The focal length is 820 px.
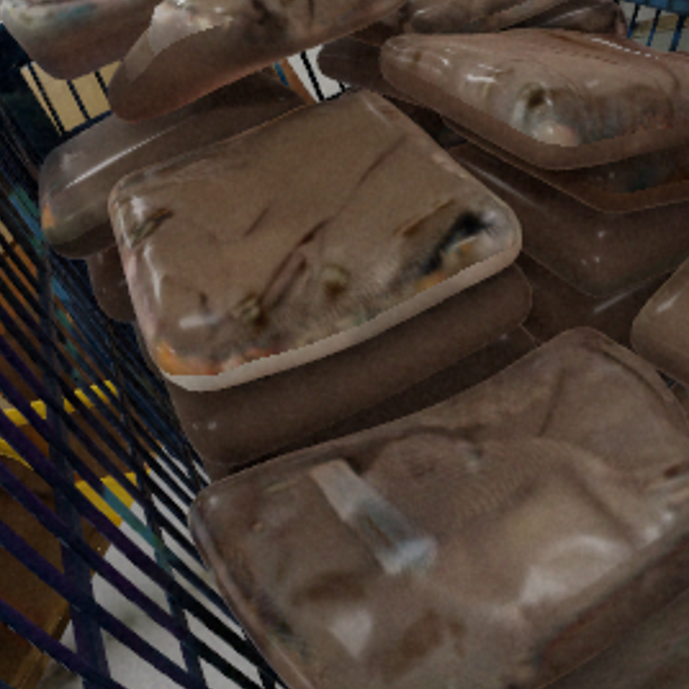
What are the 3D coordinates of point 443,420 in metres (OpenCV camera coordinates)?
(0.031, 0.024, 0.256)

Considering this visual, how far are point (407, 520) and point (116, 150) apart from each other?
0.727 ft

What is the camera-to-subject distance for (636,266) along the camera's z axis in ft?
0.945

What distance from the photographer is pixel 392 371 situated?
26.0cm

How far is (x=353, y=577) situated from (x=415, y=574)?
0.053 feet

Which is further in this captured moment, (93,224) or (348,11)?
(93,224)

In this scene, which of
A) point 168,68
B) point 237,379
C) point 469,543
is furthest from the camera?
point 168,68

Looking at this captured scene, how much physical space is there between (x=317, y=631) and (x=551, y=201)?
18.8 centimetres

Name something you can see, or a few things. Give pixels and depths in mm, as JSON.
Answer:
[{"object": "brown packet", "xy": [389, 523], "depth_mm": 225}]

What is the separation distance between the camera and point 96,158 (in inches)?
14.06

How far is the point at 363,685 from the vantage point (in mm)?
189

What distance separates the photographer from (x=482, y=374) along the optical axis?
11.02 inches

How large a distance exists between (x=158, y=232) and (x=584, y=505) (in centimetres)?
15.8

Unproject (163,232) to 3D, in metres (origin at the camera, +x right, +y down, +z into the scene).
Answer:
(-0.060, -0.036, 0.263)

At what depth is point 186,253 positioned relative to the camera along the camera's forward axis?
253mm

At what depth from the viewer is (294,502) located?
233mm

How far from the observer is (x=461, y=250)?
246 millimetres
